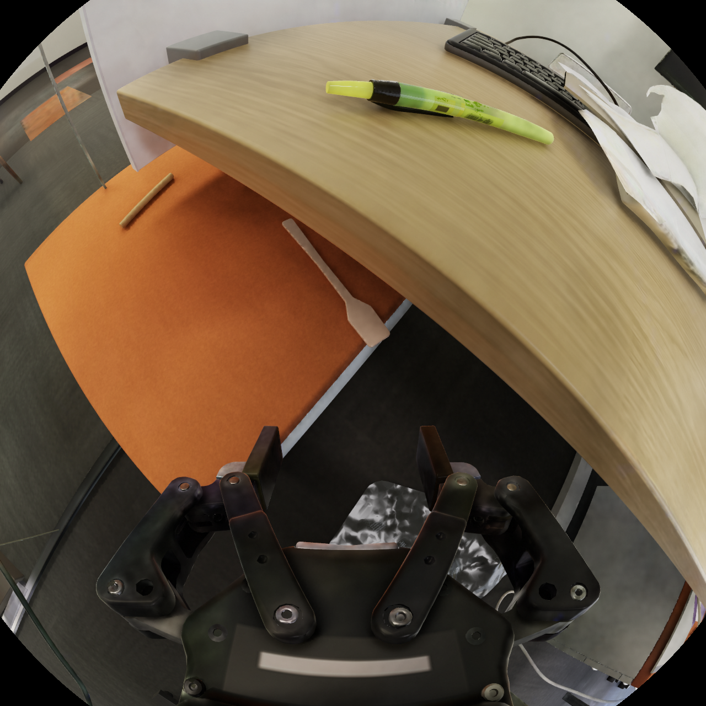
> Please tell me the depth of the yellow green highlighter pen at x=511, y=126 as seen from the camera.
5.1 inches
> For this image, determine the depth of the spot at pixel x=524, y=90.
7.5 inches
> Is it the spot at pixel x=624, y=555 or the beige utensil at x=357, y=317 that's farther from the camera?
The spot at pixel x=624, y=555
> Is the gap between the camera and the black keyboard at x=518, y=69 smaller than 20 inches? True or false?
True
